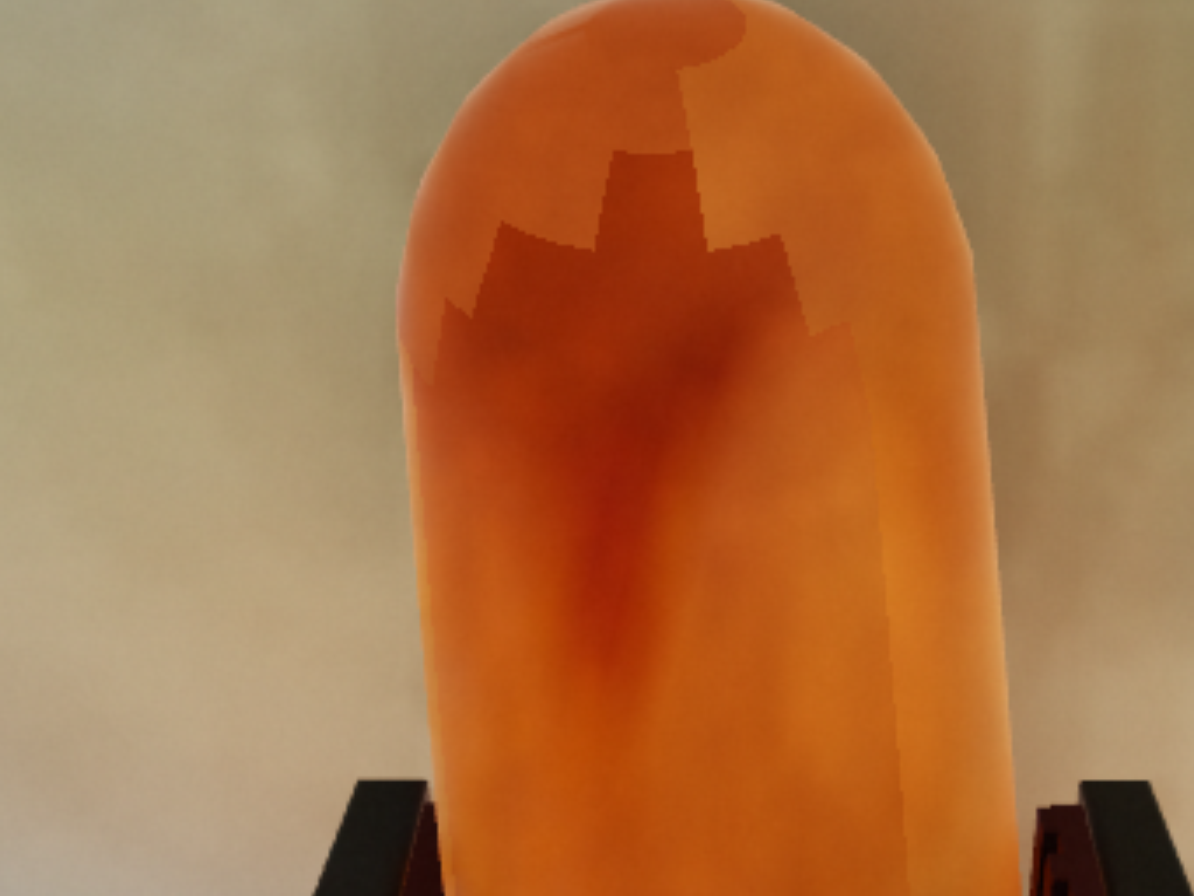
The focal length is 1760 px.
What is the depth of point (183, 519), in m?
0.148
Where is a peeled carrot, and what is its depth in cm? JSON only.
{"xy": [660, 761], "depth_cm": 8.3}
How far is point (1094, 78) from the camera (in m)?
0.109
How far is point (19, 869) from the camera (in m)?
0.193
